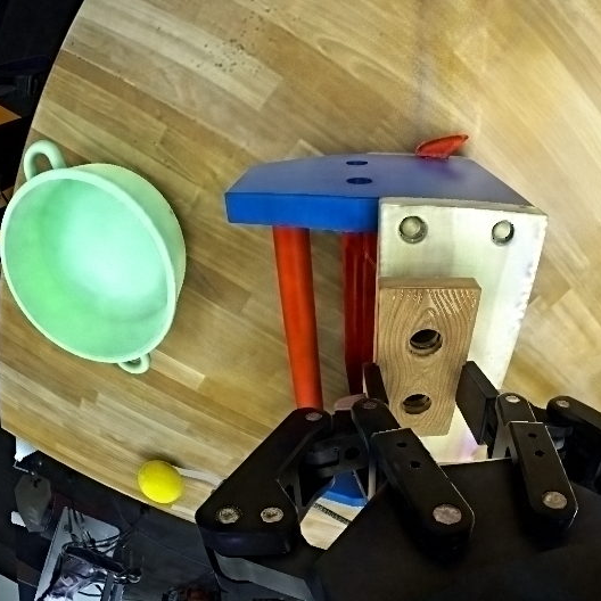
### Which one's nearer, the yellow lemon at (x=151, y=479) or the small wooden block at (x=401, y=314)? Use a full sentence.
Of the small wooden block at (x=401, y=314) and the yellow lemon at (x=151, y=479), the one nearer the lens is the small wooden block.

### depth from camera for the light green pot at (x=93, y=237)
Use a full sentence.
The estimated depth of the light green pot at (x=93, y=237) from the camera is 28.7 centimeters.

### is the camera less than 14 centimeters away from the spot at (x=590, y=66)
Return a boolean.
false

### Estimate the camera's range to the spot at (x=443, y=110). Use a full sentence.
The spot at (x=443, y=110) is at a depth of 22.0 centimeters.

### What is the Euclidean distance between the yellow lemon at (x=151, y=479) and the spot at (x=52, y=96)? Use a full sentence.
The Euclidean distance from the yellow lemon at (x=151, y=479) to the spot at (x=52, y=96) measures 41.2 centimeters.

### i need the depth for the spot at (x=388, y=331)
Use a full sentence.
Measured from the camera, the spot at (x=388, y=331) is 14.9 centimeters away.

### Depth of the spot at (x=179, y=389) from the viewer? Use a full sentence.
Relative to the camera, the spot at (x=179, y=389) sits at a depth of 37.7 centimeters.

